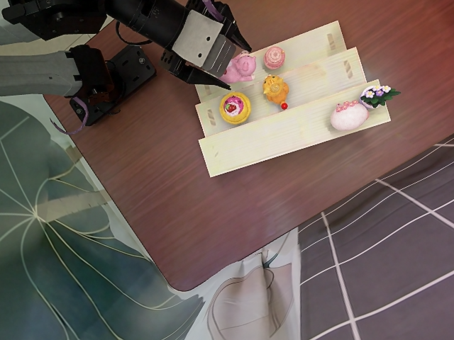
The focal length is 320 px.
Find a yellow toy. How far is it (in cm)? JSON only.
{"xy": [231, 113], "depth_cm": 53.2}
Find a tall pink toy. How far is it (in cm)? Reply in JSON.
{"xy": [272, 56], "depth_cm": 55.3}
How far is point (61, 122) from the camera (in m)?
0.76
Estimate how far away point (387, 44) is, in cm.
62.9
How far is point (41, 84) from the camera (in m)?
0.49
